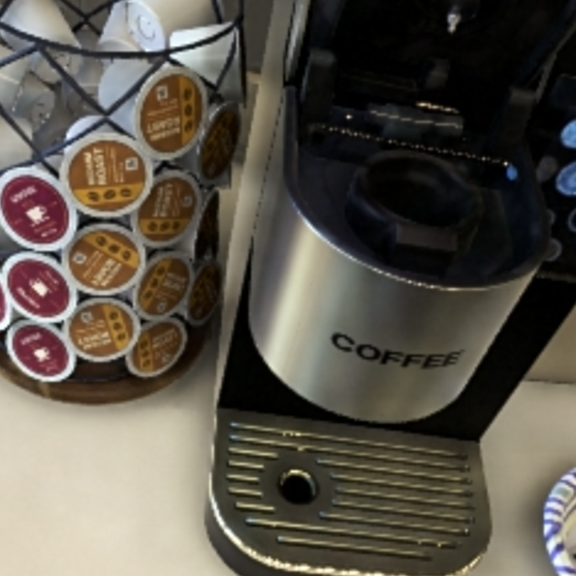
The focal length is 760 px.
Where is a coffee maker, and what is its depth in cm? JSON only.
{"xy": [473, 45], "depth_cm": 34.9}
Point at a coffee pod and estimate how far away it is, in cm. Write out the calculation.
Location: (102, 173)
Endpoints: (66, 198), (145, 151)
Size in pixels = sqrt((145 - 66)^2 + (198 - 151)^2) = 92 px
Actual size: about 5.1 cm
Depth = focal length * actual size / size in pixels = 760 * 5.1 / 92 = 42.1 cm
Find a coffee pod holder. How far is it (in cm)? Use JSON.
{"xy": [11, 99], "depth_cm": 46.4}
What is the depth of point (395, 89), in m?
0.36
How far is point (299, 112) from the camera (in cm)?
36.2
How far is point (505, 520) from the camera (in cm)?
59.2
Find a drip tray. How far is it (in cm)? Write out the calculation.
Location: (370, 530)
Endpoints: (204, 492), (491, 530)
Size in pixels = sqrt((491 - 204)^2 + (530 - 492)^2) = 290 px
Actual size: about 20.1 cm
Depth = focal length * actual size / size in pixels = 760 * 20.1 / 290 = 52.7 cm
